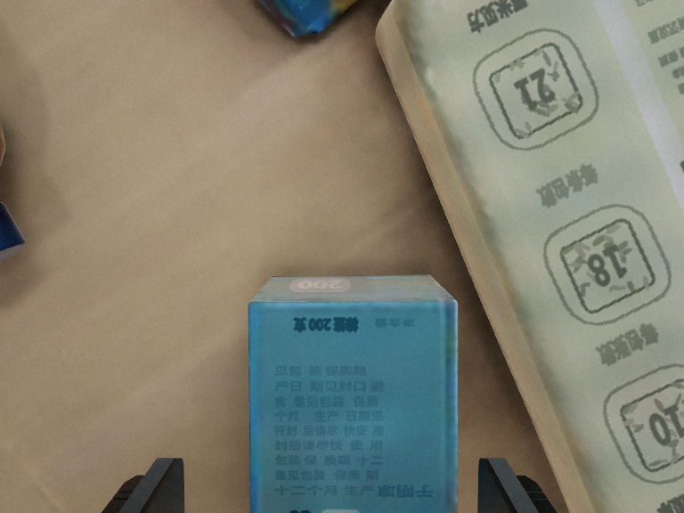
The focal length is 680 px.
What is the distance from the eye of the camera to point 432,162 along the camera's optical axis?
0.266 meters

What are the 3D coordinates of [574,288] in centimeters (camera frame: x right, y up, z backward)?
(7.8, -1.1, -22.6)

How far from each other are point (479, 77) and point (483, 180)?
3.4 centimetres

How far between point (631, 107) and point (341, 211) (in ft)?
0.406

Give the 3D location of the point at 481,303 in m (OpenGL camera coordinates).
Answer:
(0.061, -0.021, -0.298)

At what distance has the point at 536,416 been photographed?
27.7 cm

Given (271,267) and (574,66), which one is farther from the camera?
(271,267)

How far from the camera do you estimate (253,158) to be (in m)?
0.293

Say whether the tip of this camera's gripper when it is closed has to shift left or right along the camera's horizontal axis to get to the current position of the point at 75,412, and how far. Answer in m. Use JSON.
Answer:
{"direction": "left", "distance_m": 0.116}

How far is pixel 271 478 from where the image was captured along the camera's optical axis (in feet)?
0.756

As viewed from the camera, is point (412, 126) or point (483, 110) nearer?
point (483, 110)

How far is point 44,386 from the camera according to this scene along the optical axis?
0.992 ft

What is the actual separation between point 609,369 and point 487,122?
0.093m

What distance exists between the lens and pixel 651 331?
22.6 cm

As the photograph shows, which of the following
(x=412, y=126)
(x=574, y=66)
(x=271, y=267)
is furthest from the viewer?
(x=271, y=267)

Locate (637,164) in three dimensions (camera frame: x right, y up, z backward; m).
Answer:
(0.096, 0.030, -0.220)

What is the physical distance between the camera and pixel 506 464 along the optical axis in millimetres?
187

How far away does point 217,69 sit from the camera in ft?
0.949

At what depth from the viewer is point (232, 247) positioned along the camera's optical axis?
0.972ft

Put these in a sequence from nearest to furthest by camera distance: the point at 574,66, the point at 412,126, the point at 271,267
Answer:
the point at 574,66, the point at 412,126, the point at 271,267

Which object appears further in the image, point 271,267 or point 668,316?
point 271,267

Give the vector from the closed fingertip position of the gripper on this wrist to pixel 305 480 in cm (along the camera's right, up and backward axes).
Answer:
(-0.9, -0.9, -2.9)

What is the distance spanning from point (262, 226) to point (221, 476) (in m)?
0.115

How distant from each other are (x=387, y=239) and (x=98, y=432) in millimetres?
156

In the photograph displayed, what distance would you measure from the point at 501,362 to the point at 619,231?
98 mm

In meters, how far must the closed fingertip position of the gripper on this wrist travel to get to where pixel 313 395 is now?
0.033

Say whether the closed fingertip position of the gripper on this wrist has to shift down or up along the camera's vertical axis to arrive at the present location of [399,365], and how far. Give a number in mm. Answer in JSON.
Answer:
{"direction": "up", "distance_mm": 30}
